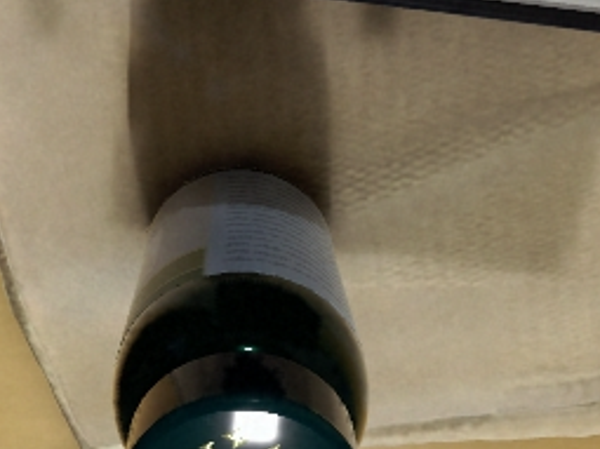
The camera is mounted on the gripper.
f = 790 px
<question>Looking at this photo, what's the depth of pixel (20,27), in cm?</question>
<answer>Approx. 19.5 cm</answer>
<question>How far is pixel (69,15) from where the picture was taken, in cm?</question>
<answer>Approx. 19.4 cm</answer>
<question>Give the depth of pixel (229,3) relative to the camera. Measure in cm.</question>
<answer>Approx. 19.7 cm</answer>
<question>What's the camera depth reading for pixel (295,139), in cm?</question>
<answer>Approx. 20.9 cm</answer>
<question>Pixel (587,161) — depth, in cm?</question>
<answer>Approx. 21.9 cm</answer>
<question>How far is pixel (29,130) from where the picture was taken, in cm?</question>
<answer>Approx. 20.4 cm</answer>
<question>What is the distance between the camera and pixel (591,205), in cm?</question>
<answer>Approx. 22.4 cm</answer>
